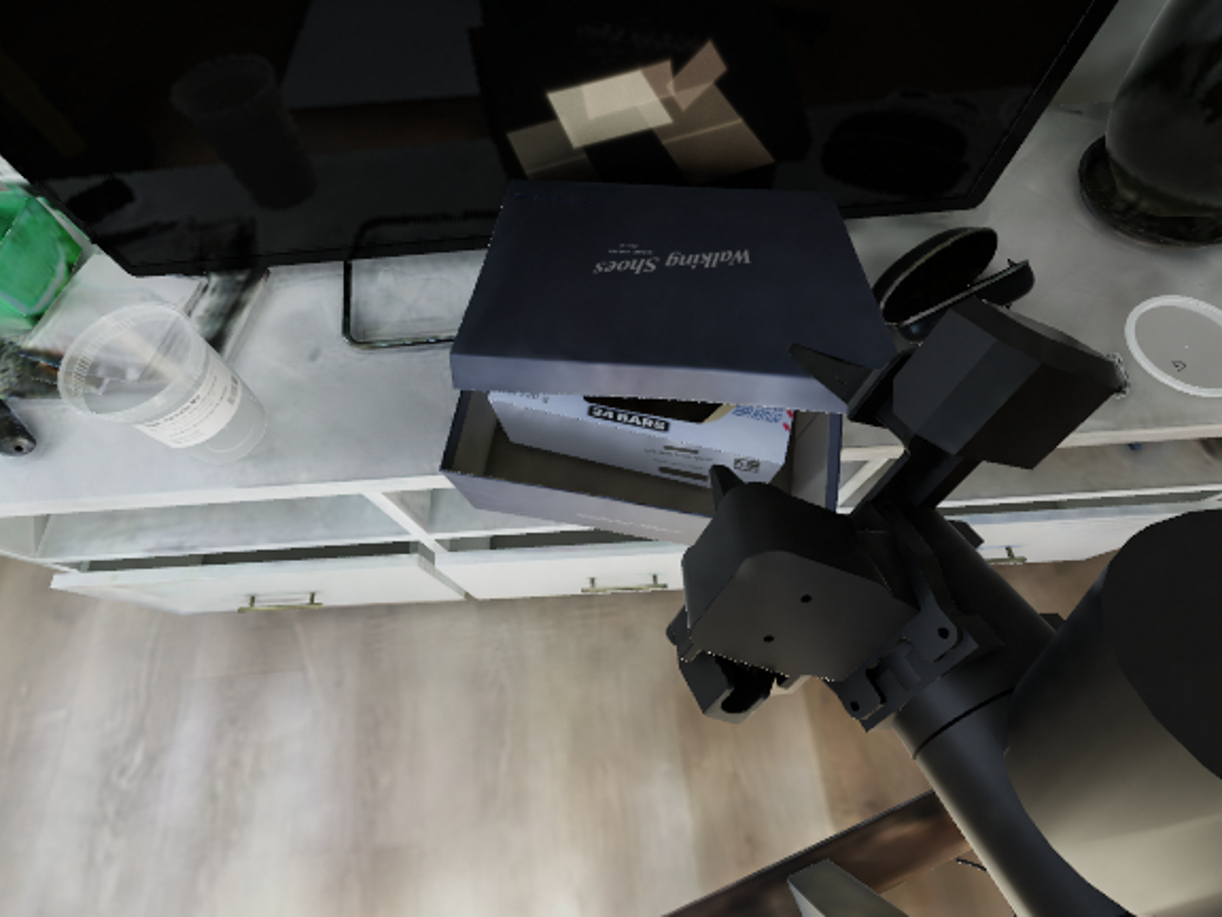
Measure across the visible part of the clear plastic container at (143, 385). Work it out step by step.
Physical size ≈ 11.4 cm
Edge pixels: (146, 439), (191, 323)
Apparent size = sqrt((191 - 146)^2 + (439 - 323)^2) = 124 px
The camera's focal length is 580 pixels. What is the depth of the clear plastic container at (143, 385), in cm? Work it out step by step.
Distance from the camera = focal length * physical size / apparent size = 580 * 11.4 / 124 = 53.3 cm
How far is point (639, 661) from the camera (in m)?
1.074
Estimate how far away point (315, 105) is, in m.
0.491
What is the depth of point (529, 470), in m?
0.573
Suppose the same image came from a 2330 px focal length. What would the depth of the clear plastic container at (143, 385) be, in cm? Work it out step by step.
Distance from the camera = focal length * physical size / apparent size = 2330 * 11.4 / 124 = 214.2 cm
